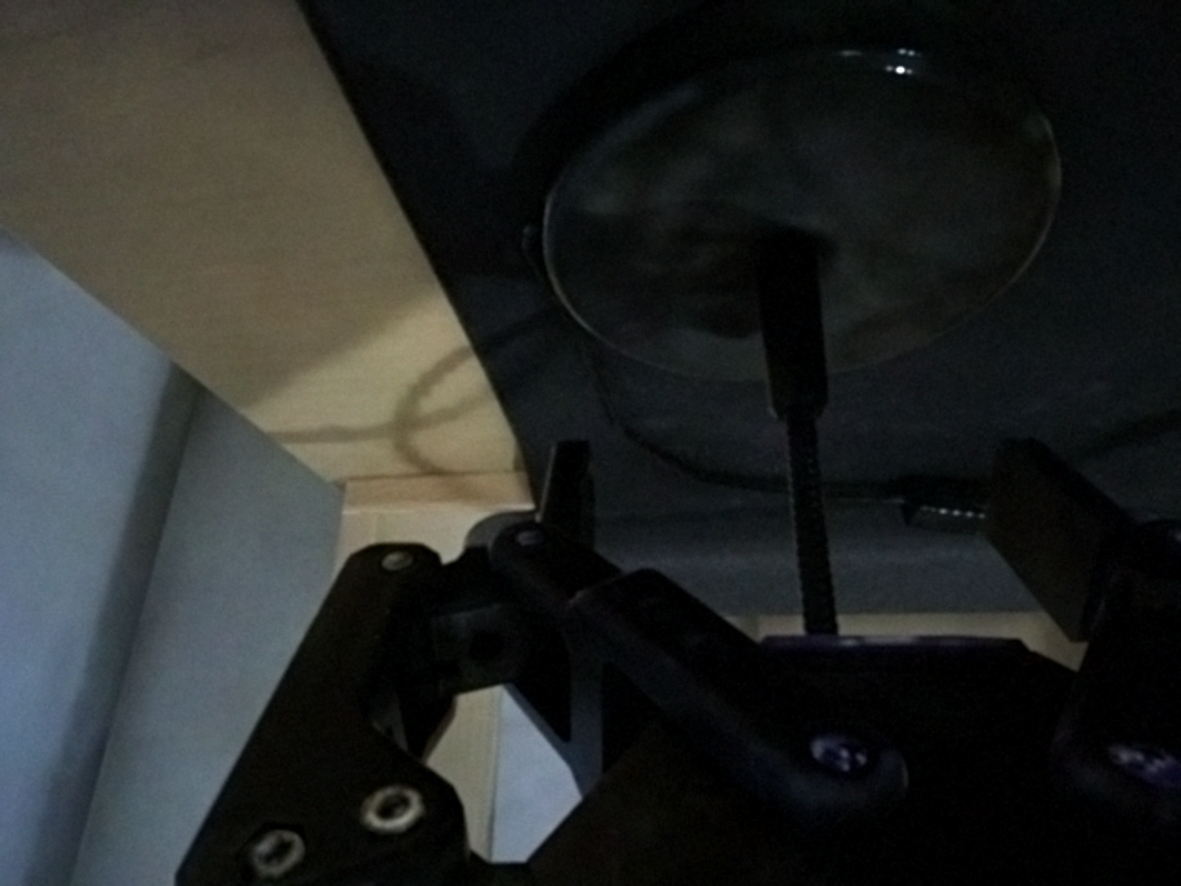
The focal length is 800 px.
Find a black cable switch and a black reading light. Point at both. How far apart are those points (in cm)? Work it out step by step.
Black cable switch: pixel (966, 514), depth ≈ 32.8 cm
Black reading light: pixel (797, 140), depth ≈ 16.3 cm
Gap in the image plane ≈ 14.4 cm
Depth gap = 32.8 - 16.3 = 16.5 cm
Total distance = sqrt(gap in the image plane^2 + depth gap^2) = sqrt(14.4^2 + 16.5^2) = 21.9 cm
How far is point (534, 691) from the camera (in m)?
0.12
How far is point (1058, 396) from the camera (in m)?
0.30
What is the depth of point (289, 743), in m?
0.08
